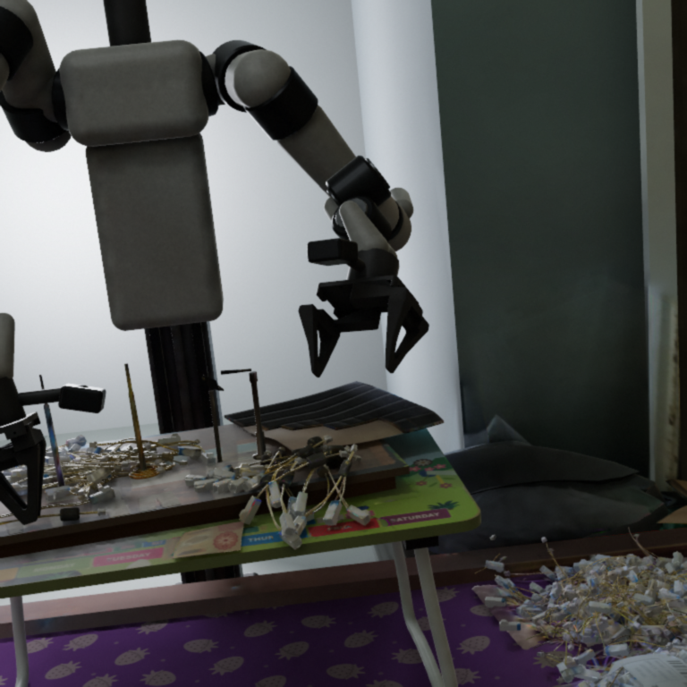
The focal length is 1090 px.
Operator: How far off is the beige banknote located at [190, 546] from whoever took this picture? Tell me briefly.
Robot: That's 1.09 meters.
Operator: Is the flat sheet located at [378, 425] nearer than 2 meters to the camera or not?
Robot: Yes
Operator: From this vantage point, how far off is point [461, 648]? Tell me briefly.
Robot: Somewhere near 1.36 meters.
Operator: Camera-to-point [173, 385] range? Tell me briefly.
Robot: I'd estimate 1.80 meters.
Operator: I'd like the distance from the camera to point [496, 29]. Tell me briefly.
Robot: Looks like 1.71 meters.
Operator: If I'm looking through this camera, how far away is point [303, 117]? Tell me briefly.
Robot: That's 1.50 meters.
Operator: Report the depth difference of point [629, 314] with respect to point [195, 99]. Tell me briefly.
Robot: 0.30 meters farther.
